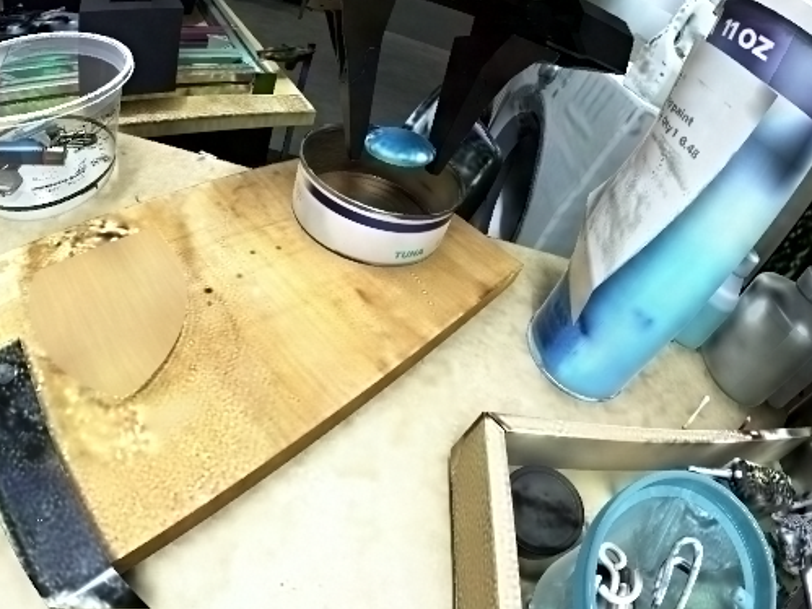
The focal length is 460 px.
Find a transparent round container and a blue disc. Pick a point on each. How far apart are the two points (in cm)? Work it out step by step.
Transparent round container: pixel (48, 134), depth: about 15.2 cm
Blue disc: pixel (401, 145), depth: about 18.7 cm
Difference in the image plane: about 15.9 cm
Depth difference = 18.7 - 15.2 = 3.5 cm
Total distance = sqrt(difference in the image plane^2 + depth difference^2) = sqrt(15.9^2 + 3.5^2) = 16.3 cm
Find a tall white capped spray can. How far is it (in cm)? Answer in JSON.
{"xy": [646, 219], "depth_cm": 16.0}
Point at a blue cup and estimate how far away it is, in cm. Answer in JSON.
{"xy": [682, 573], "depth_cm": 11.6}
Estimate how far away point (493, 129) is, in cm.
125.0
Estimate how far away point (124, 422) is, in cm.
11.7
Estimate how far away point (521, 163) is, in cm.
134.3
